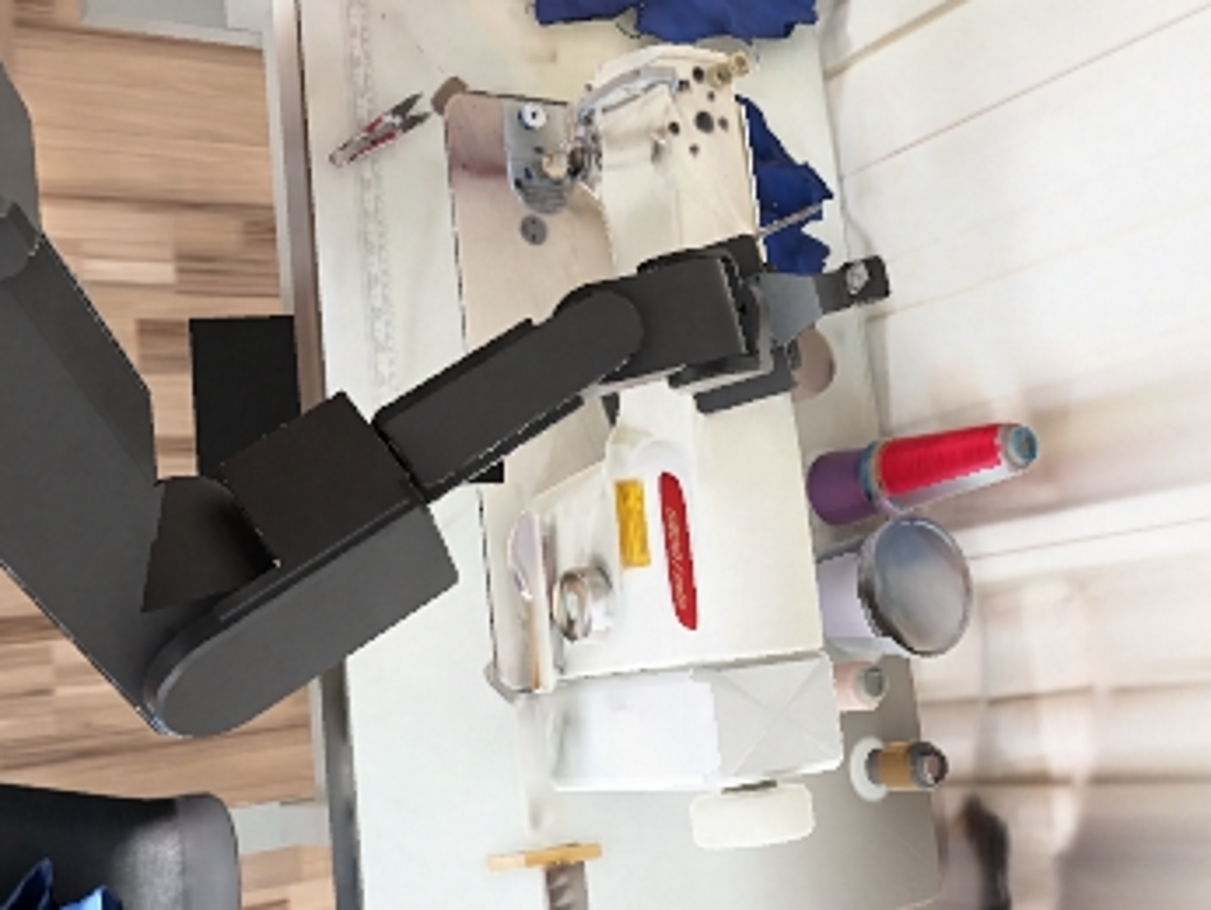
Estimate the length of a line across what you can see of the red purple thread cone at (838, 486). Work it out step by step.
Physical size ≈ 6.5 cm
Edge pixels: (829, 452), (849, 524)
Apparent size = √((849 - 829)² + (524 - 452)²) = 75 px
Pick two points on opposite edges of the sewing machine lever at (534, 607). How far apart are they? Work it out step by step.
Physical size ≈ 12.7 cm
Edge pixels: (519, 514), (548, 689)
Apparent size = √((548 - 519)² + (689 - 514)²) = 177 px
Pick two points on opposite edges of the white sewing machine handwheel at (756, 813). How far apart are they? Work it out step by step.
Physical size ≈ 7.9 cm
Edge pixels: (693, 822), (811, 806)
Apparent size = √((811 - 693)² + (822 - 806)²) = 119 px
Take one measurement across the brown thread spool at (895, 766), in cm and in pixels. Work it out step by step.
Physical size ≈ 7.2 cm
Edge pixels: (865, 766), (948, 766)
Apparent size = 948 - 865 = 83 px
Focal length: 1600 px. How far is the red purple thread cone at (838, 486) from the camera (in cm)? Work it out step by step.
Distance = focal length × physical size / apparent size = 1600 × 6.5 / 75 = 138.7 cm
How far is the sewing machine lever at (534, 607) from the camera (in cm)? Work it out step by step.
Distance = focal length × physical size / apparent size = 1600 × 12.7 / 177 = 114.8 cm
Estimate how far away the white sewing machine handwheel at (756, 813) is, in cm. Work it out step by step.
Distance = focal length × physical size / apparent size = 1600 × 7.9 / 119 = 106.2 cm
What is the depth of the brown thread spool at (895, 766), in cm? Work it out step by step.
Distance = focal length × physical size / apparent size = 1600 × 7.2 / 83 = 138.8 cm
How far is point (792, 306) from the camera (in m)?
0.98
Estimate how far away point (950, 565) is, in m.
1.36
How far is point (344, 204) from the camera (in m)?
1.21
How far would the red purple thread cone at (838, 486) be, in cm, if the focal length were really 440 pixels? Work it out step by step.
Distance = focal length × physical size / apparent size = 440 × 6.5 / 75 = 38.1 cm
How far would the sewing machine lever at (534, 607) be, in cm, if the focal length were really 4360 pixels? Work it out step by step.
Distance = focal length × physical size / apparent size = 4360 × 12.7 / 177 = 312.8 cm
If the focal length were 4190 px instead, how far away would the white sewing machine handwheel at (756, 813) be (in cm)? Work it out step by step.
Distance = focal length × physical size / apparent size = 4190 × 7.9 / 119 = 278.2 cm
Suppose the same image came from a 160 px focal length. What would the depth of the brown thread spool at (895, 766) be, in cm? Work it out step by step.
Distance = focal length × physical size / apparent size = 160 × 7.2 / 83 = 13.9 cm
